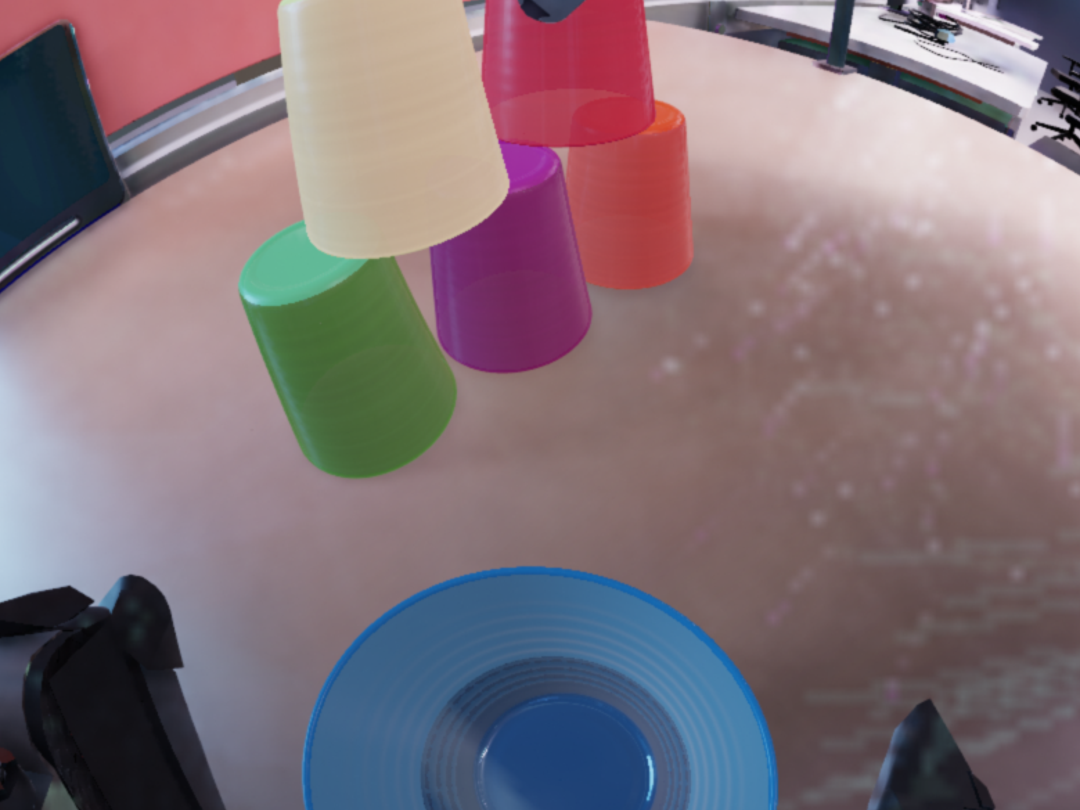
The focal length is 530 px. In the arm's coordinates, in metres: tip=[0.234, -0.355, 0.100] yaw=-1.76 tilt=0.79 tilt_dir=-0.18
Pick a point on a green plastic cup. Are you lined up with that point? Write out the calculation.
Green plastic cup: at (396, 387)
Spot straight below the gripper: (549, 743)
Error right in the picture ≈ -0.062 m
Error up in the picture ≈ 0.112 m
Picture right, in the arm's axes = (cos(yaw), sin(yaw)) = (cos(-1.76), sin(-1.76)) = (-0.188, -0.982)
Picture up, in the arm's axes = (-sin(yaw), cos(yaw)) = (0.982, -0.188)
Move = error right × picture right + error up × picture up = -0.062 × (-0.188, -0.982) + 0.112 × (0.982, -0.188) = (0.122, 0.040) m
New position = tip + move = (0.234, -0.355) + (0.122, 0.040) = (0.356, -0.315) m
Distance to move = √(0.122² + 0.040²) = 0.128 m
Lined up (within 0.02 m)? 0.128 ≥ 0.02, so no
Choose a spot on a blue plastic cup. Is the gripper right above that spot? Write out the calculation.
Blue plastic cup: at (499, 701)
Spot straight below the gripper: (549, 743)
Error right in the picture ≈ -0.012 m
Error up in the picture ≈ 0.010 m
Picture right, in the arm's axes = (cos(yaw), sin(yaw)) = (cos(-1.76), sin(-1.76)) = (-0.188, -0.982)
Picture up, in the arm's axes = (-sin(yaw), cos(yaw)) = (0.982, -0.188)
Move = error right × picture right + error up × picture up = -0.012 × (-0.188, -0.982) + 0.010 × (0.982, -0.188) = (0.012, 0.010) m
New position = tip + move = (0.234, -0.355) + (0.012, 0.010) = (0.246, -0.345) m
Distance to move = √(0.012² + 0.010²) = 0.016 m
Lined up (within 0.02 m)? 0.016 < 0.02, so yes
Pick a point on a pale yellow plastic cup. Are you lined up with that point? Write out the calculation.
Pale yellow plastic cup: at (406, 71)
Spot straight below the gripper: (549, 743)
Error right in the picture ≈ -0.041 m
Error up in the picture ≈ 0.137 m
Picture right, in the arm's axes = (cos(yaw), sin(yaw)) = (cos(-1.76), sin(-1.76)) = (-0.188, -0.982)
Picture up, in the arm's axes = (-sin(yaw), cos(yaw)) = (0.982, -0.188)
Move = error right × picture right + error up × picture up = -0.041 × (-0.188, -0.982) + 0.137 × (0.982, -0.188) = (0.142, 0.015) m
New position = tip + move = (0.234, -0.355) + (0.142, 0.015) = (0.376, -0.340) m
Distance to move = √(0.142² + 0.015²) = 0.143 m
Lined up (within 0.02 m)? 0.143 ≥ 0.02, so no
